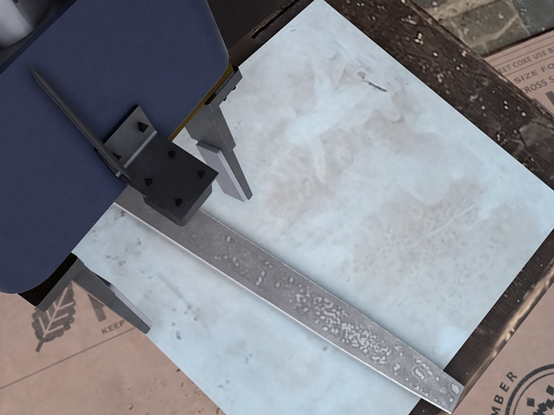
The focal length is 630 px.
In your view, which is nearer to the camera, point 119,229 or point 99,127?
point 99,127

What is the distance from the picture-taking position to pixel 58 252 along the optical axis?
0.870 ft

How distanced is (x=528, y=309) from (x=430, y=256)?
8.1cm

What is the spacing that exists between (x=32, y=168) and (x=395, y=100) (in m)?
0.295

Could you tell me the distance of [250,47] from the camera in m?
0.485

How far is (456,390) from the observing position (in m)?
0.397

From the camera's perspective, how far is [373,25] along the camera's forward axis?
50.4cm

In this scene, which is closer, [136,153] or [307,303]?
[136,153]

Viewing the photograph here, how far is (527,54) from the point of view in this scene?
109.1 cm

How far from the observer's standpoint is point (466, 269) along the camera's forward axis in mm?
428

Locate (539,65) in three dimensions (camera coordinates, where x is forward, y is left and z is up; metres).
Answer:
(1.087, -0.449, 0.244)

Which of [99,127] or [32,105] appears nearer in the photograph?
[32,105]

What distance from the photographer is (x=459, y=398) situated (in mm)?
416

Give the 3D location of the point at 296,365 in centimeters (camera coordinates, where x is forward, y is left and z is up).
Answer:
(39.5, -1.2, -9.8)

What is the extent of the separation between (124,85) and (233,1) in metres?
0.535

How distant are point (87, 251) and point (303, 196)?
0.480 feet

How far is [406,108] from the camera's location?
0.464 metres
